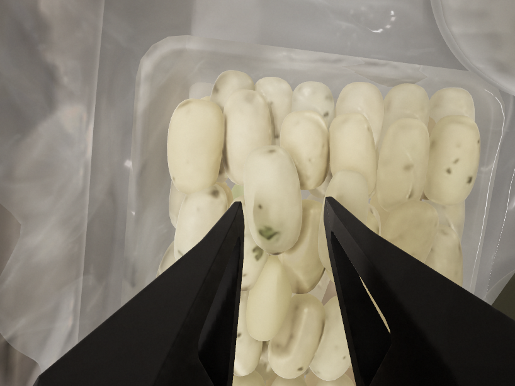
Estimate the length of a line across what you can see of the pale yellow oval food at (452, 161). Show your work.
True size ~ 5.7 cm
Opposite edges: (447, 205), (458, 115)
Size in the image = sqrt((458 - 447)**2 + (205 - 115)**2) = 91 px
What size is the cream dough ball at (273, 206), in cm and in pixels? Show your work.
True size ~ 5.6 cm
Opposite edges: (267, 145), (278, 252)
Size in the image = sqrt((278 - 267)**2 + (252 - 145)**2) = 108 px
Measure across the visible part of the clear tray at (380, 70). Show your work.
True size ~ 5.5 cm
Opposite edges: (347, 68), (425, 78)
Size in the image = sqrt((425 - 347)**2 + (78 - 68)**2) = 79 px
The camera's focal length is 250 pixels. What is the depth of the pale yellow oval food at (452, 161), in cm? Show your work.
Depth = focal length * true size / size in the image = 250 * 5.7 / 91 = 15.7 cm
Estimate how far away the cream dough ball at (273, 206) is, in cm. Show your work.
Depth = focal length * true size / size in the image = 250 * 5.6 / 108 = 13.0 cm
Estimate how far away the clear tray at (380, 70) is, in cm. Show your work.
Depth = focal length * true size / size in the image = 250 * 5.5 / 79 = 17.4 cm
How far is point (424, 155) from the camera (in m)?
0.15
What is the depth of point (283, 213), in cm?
12.4
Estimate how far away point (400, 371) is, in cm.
5.1
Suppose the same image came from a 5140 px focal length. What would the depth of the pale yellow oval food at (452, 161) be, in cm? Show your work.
Depth = focal length * true size / size in the image = 5140 * 5.7 / 91 = 322.0 cm
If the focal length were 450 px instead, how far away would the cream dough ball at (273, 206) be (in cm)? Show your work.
Depth = focal length * true size / size in the image = 450 * 5.6 / 108 = 23.3 cm
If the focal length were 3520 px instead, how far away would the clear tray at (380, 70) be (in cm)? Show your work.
Depth = focal length * true size / size in the image = 3520 * 5.5 / 79 = 245.1 cm
